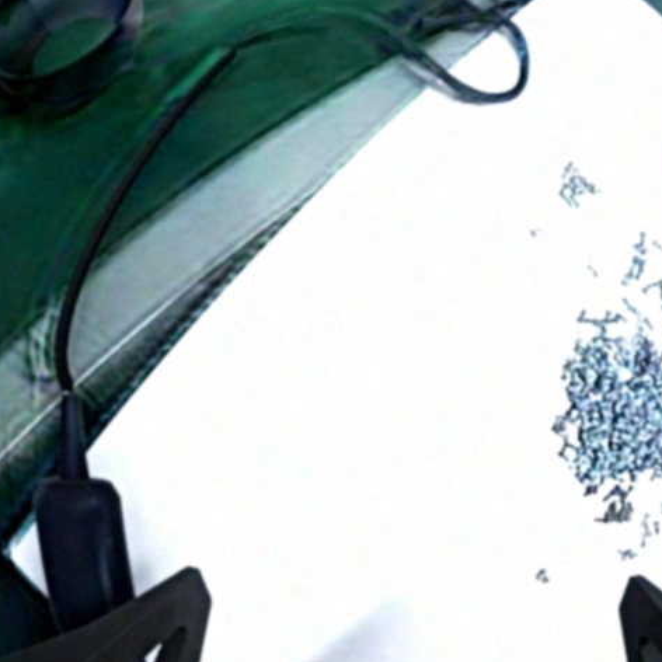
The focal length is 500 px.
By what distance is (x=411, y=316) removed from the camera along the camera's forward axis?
0.202 metres

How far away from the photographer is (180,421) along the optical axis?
18.9cm

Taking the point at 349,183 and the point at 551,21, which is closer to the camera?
the point at 349,183

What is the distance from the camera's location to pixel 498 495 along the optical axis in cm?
19.3

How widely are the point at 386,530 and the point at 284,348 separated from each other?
0.268 feet

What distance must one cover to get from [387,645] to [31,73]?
0.322 metres

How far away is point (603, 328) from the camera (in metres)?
0.206

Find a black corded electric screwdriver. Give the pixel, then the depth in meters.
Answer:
(98, 588), 0.148 meters

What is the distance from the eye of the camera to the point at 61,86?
0.191 meters

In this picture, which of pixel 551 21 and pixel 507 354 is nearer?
pixel 507 354

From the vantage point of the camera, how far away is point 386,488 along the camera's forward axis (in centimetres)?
19.0

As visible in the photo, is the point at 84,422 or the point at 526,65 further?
the point at 526,65

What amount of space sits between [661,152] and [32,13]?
1.217 ft

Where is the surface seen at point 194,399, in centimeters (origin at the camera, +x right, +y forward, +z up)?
(-5.4, 19.1, -2.7)

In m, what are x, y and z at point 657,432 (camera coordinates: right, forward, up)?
(0.150, 0.198, -0.053)

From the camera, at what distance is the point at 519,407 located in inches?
7.84

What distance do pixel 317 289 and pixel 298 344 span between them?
2.3 centimetres

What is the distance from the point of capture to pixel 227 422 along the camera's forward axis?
0.625 feet
